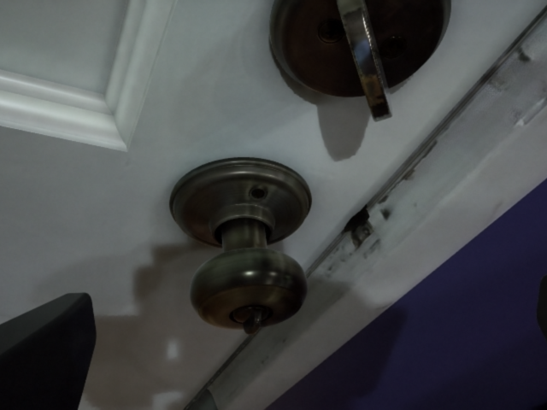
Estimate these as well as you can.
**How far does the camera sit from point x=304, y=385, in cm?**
50.0cm from the camera.

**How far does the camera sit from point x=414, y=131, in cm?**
24.8cm from the camera.

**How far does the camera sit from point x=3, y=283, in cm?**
32.7cm from the camera.

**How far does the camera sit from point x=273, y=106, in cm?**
23.0cm from the camera.

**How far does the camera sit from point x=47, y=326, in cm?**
8.8cm from the camera.

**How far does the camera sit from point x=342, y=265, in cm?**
32.0cm from the camera.

